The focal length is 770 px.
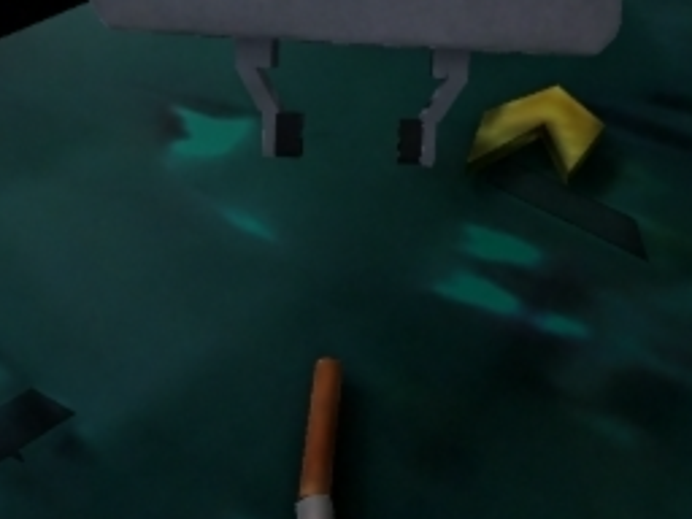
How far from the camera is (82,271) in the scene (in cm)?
40.0

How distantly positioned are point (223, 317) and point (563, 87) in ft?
0.912

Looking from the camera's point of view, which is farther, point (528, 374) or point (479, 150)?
point (479, 150)

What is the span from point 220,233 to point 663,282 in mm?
233

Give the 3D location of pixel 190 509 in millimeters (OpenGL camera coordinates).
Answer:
(-61, -98, -316)

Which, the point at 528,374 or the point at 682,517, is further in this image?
the point at 528,374

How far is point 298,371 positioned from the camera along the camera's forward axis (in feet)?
1.171

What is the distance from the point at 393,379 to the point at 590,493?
0.311 ft

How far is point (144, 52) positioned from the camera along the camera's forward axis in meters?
0.534

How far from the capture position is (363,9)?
10.93 inches

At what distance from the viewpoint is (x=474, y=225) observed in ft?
1.366

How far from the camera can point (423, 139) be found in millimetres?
298

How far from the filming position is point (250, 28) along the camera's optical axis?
28.3 centimetres

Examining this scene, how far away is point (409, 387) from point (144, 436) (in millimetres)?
116

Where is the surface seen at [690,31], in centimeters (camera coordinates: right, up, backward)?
(25.6, 16.9, -54.6)

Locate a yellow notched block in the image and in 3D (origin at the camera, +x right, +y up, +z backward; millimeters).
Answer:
[571,128], at (136, 79, -452)

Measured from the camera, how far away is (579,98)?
0.492 m
